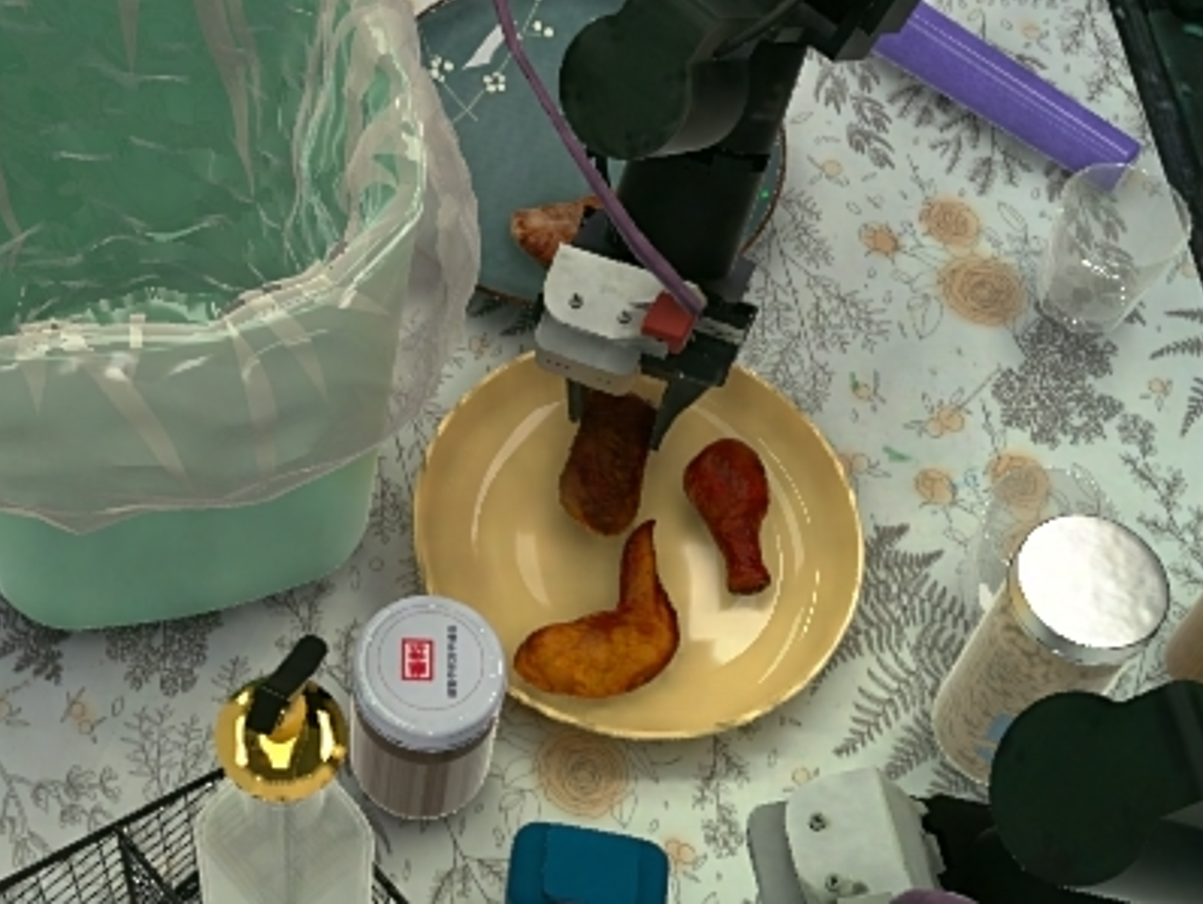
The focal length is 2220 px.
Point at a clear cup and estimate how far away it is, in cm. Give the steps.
Pixel: (1089, 273)
Edges: (1044, 310), (1158, 178)
Span in the image = sqrt((1158 - 1044)^2 + (310 - 178)^2) = 174 px
Real span: about 8.2 cm
Depth = focal length * real span / span in the image = 2220 * 8.2 / 174 = 104.6 cm
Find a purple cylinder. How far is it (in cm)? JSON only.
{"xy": [968, 74], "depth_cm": 113.7}
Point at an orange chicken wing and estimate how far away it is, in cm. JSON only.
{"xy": [584, 669], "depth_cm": 95.7}
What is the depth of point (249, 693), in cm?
66.7
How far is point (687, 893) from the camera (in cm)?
92.7
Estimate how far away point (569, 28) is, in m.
1.176
